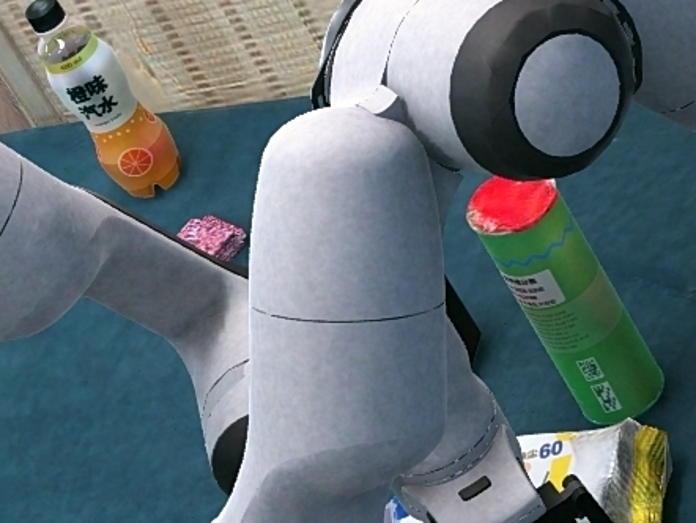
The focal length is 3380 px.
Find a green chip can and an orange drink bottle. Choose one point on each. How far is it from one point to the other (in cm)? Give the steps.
Green chip can: at (586, 303), depth: about 243.0 cm
Orange drink bottle: at (66, 60), depth: about 292.1 cm
Offset across the image: about 44.5 cm
Depth offset = 292.1 - 243.0 = 49.1 cm
Straight-line distance = sqrt(offset across the image^2 + depth offset^2) = sqrt(44.5^2 + 49.1^2) = 66.3 cm
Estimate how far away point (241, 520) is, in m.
1.902
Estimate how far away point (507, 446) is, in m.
2.174
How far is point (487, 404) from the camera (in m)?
2.181
